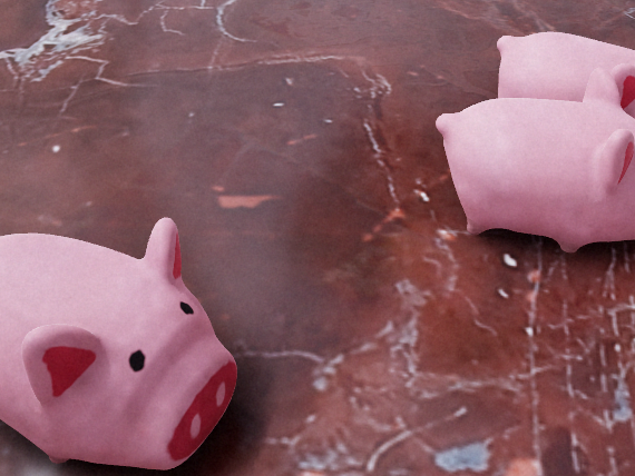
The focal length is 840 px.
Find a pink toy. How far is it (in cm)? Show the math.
Location: (528, 145)
Edge pixels: (538, 99), (581, 245)
Size in pixels = √((581 - 538)² + (245 - 99)²) = 152 px
True size ≈ 3.1 cm
Distance from the camera = focal length · true size / size in pixels = 840 · 3.1 / 152 = 17.1 cm
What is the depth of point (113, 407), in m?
0.113
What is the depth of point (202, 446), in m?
0.128
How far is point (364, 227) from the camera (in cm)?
17.5
